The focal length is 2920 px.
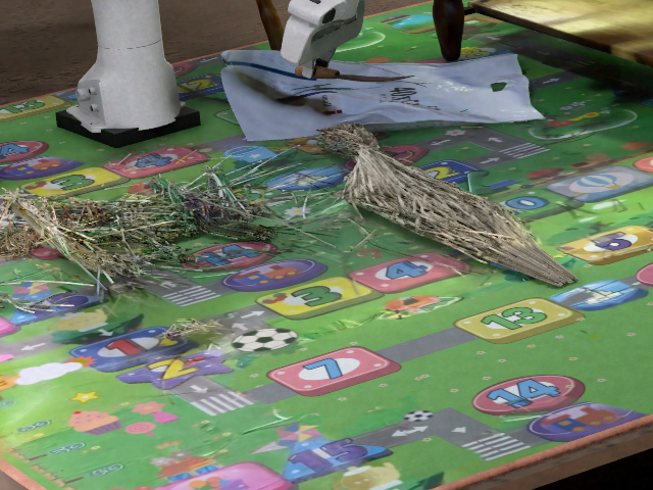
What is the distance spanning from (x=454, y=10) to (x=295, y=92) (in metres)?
0.353

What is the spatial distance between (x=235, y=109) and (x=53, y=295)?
892mm

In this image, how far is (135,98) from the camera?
16.270 ft

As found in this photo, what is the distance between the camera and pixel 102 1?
491.4 cm

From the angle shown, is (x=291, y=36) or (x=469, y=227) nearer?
(x=469, y=227)

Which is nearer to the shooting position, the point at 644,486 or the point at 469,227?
the point at 644,486

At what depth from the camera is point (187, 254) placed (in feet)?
14.269

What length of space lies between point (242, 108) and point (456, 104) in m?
0.368

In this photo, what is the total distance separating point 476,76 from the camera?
515.9 centimetres

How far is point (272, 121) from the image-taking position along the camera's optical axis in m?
4.990

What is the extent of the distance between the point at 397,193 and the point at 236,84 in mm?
688

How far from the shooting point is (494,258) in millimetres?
4208

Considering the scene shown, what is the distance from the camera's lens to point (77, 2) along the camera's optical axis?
600.5 cm

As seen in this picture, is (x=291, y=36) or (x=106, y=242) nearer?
(x=106, y=242)

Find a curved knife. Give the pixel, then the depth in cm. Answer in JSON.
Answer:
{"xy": [320, 70], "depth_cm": 482.6}

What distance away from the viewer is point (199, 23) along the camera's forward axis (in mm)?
5744

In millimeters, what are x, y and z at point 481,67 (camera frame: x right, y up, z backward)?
(274, 314, -5188)

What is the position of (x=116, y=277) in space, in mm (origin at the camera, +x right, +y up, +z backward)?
(-308, -47, -4302)
